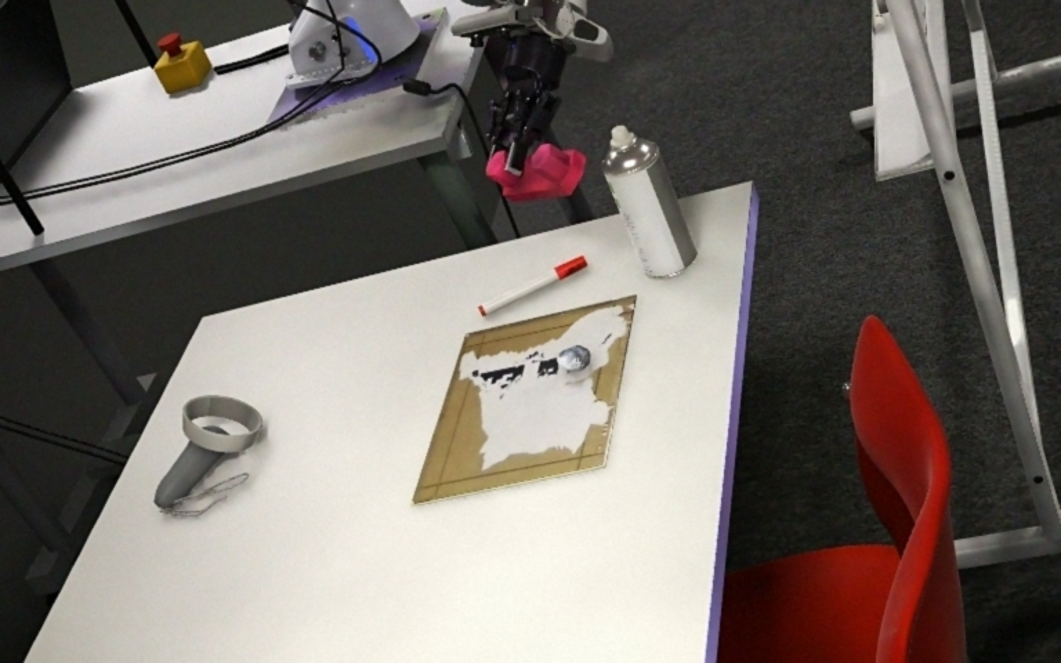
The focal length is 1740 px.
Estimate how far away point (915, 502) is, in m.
1.620
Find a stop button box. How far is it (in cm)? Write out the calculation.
Location: (189, 71)
Endpoints: (167, 36), (193, 88)
Span in the image = √((193 - 167)² + (88 - 36)²) = 58 px
Actual span ≈ 9.7 cm
Depth = focal length · actual span / span in the image = 1740 · 9.7 / 58 = 291.0 cm
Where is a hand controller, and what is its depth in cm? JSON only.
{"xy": [207, 444], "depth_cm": 193.4}
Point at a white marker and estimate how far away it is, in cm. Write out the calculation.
Location: (514, 296)
Endpoints: (479, 312), (556, 274)
Span in the image = √((556 - 479)² + (312 - 274)²) = 86 px
Actual span ≈ 9.8 cm
Depth = focal length · actual span / span in the image = 1740 · 9.8 / 86 = 198.3 cm
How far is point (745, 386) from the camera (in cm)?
298.1
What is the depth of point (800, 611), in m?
1.885
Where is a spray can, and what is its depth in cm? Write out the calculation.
Location: (670, 238)
Endpoints: (616, 125), (678, 275)
Span in the image = √((678 - 616)² + (275 - 125)²) = 162 px
Actual span ≈ 18.5 cm
Depth = focal length · actual span / span in the image = 1740 · 18.5 / 162 = 198.7 cm
